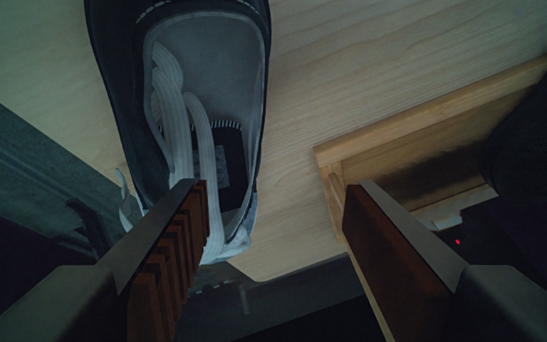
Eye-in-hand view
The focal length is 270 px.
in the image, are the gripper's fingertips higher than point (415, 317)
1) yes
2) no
1)
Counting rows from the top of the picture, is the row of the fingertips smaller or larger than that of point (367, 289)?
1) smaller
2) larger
1)
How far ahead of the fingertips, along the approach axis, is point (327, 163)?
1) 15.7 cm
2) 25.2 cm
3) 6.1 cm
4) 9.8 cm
1)
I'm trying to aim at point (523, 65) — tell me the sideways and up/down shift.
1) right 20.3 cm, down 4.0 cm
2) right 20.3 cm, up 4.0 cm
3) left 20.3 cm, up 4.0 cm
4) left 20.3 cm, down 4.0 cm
2)
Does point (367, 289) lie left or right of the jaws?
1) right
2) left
1)
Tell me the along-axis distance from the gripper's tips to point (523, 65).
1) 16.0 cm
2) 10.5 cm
1)
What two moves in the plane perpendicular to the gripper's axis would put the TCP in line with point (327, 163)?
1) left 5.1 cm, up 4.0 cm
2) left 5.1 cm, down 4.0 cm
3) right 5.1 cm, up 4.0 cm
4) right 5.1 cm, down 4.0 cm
4)
